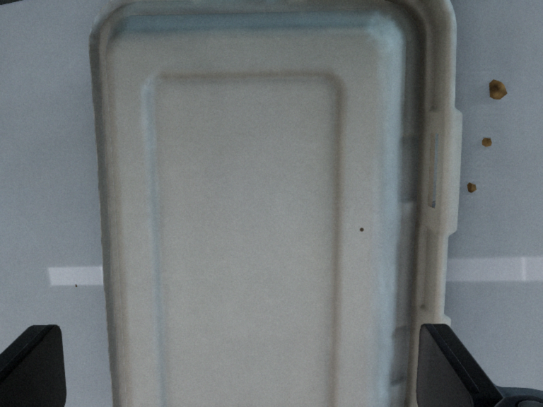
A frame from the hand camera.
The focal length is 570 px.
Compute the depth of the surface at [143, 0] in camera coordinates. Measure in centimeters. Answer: 24.3 cm.
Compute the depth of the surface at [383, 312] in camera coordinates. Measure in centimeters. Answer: 22.8 cm.
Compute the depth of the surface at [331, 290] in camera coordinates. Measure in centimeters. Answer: 22.6 cm.
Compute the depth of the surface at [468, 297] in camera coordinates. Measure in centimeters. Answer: 27.4 cm.
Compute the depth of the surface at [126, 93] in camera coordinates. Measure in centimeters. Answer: 22.0 cm.
